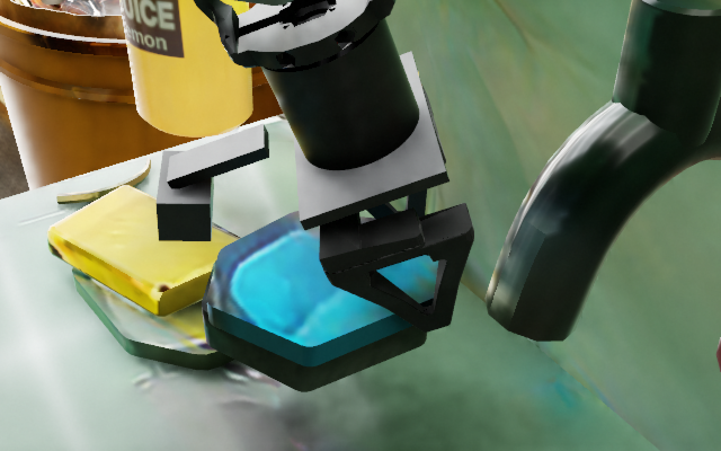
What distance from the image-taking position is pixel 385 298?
41.9cm

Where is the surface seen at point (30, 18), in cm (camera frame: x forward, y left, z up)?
(94.5, 34.5, 21.6)

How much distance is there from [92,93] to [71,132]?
0.241ft

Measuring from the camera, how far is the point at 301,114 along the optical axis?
1.252ft

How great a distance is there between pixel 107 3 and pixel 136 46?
1.334 feet

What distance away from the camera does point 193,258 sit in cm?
56.3

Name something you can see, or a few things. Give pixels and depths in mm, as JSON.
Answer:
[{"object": "flat slab", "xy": [158, 343], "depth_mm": 532}, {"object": "thin curved band", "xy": [70, 199], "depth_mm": 666}]

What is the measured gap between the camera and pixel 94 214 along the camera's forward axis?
0.599 m

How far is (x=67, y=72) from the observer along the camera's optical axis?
37.23 inches

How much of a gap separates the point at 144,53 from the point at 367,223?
0.293 meters

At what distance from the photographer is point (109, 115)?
0.970m

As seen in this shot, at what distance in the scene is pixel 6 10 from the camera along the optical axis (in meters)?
0.975

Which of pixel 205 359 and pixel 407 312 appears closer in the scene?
pixel 407 312

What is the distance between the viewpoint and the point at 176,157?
424mm

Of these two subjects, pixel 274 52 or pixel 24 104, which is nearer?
pixel 274 52

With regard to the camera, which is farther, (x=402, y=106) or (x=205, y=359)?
(x=205, y=359)

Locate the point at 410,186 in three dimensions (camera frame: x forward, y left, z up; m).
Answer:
(0.375, -0.021, 0.016)

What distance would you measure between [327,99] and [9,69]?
2.381ft
